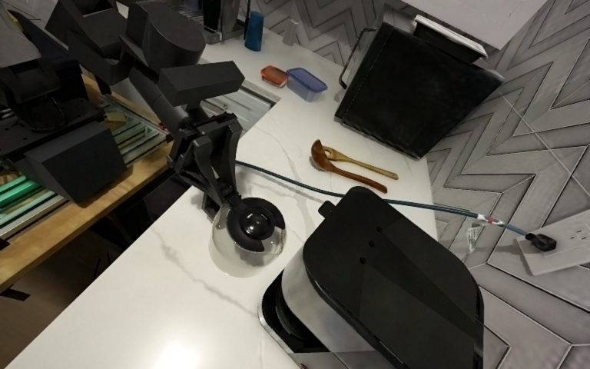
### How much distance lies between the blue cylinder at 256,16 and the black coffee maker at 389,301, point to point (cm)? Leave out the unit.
112.9

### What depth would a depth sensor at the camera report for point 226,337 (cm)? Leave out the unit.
32.5

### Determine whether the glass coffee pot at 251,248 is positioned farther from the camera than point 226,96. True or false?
False

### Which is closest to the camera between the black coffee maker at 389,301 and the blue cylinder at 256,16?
black coffee maker

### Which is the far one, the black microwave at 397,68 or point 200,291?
black microwave at 397,68

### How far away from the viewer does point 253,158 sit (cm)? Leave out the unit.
57.2

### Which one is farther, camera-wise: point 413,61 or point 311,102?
point 311,102

